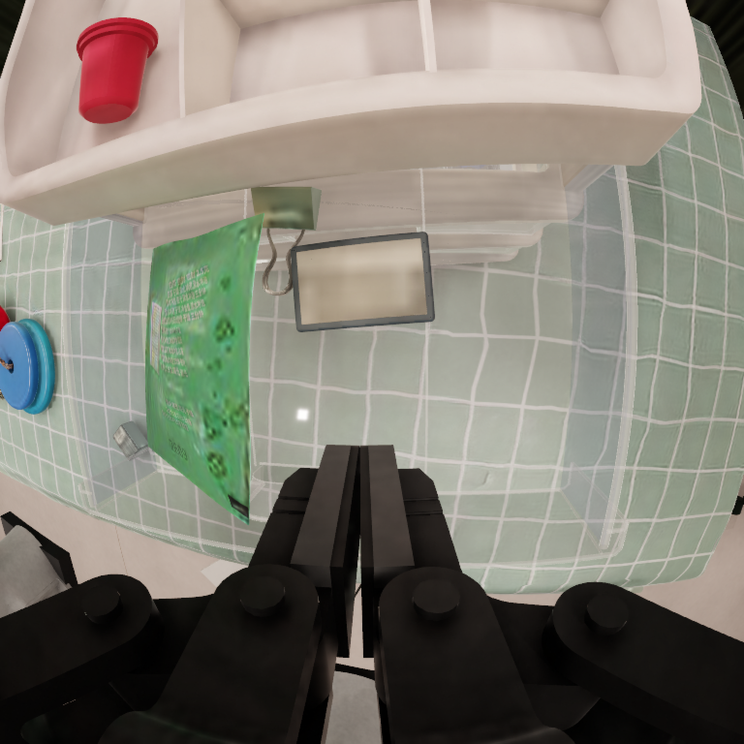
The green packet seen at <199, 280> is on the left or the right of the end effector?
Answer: Left
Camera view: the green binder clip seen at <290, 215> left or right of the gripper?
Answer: Left
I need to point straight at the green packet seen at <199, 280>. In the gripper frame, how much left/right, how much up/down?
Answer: 5.8 cm left and 4.3 cm up
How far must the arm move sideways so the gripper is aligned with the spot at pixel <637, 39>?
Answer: 7.2 cm right
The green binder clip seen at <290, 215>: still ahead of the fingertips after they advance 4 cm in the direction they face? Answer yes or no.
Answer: Yes
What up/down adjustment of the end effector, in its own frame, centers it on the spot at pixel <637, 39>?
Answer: 11.4 cm up
